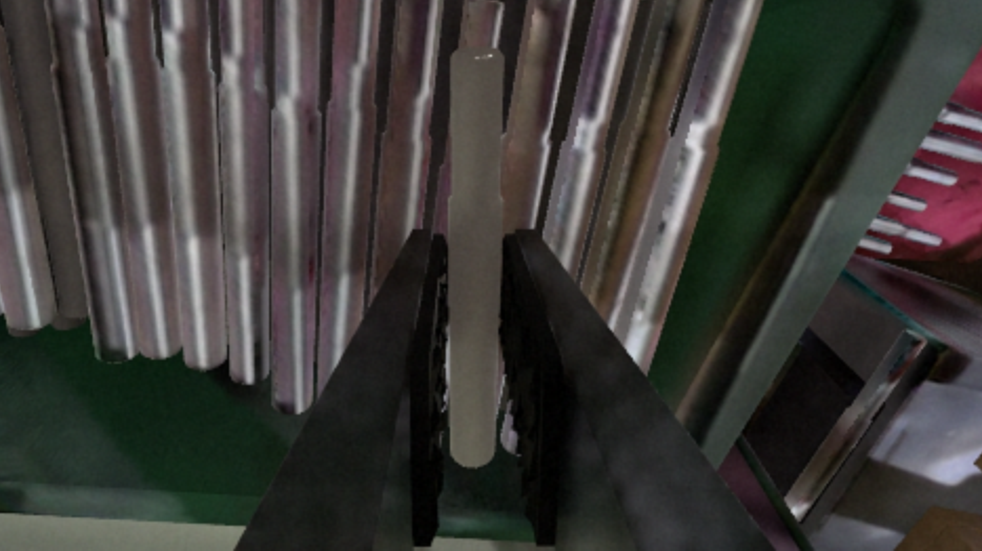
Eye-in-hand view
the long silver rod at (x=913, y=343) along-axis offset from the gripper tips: 8.6 cm
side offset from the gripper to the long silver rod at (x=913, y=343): 16.0 cm right
